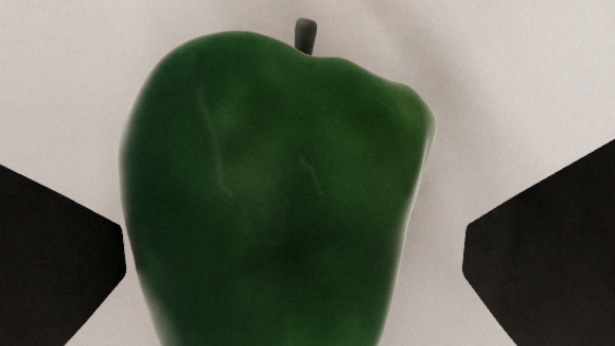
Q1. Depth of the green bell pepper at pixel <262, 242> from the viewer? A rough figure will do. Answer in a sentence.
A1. The depth of the green bell pepper at pixel <262, 242> is 7 centimetres.

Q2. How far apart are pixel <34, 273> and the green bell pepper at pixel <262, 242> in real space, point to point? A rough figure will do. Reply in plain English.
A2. Straight-line distance, pixel <34, 273> to the green bell pepper at pixel <262, 242>: 4 centimetres.

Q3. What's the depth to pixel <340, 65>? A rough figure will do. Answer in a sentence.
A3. In camera coordinates, pixel <340, 65> has a depth of 7 centimetres.

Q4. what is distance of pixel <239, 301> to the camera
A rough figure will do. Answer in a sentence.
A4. From where the picture was taken, pixel <239, 301> is about 7 centimetres away.

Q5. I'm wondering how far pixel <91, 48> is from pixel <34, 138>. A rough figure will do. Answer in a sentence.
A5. Taking depth into account, pixel <34, 138> and pixel <91, 48> are 4 centimetres apart.

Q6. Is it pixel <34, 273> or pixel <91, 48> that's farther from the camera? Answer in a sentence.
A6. Comparing how far pixel <34, 273> and pixel <91, 48> are from the camera, the farther is pixel <91, 48>.

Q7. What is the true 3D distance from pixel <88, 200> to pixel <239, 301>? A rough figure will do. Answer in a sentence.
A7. The distance separating pixel <88, 200> and pixel <239, 301> is roughly 9 centimetres.

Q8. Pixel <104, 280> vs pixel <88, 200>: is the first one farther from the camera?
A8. no

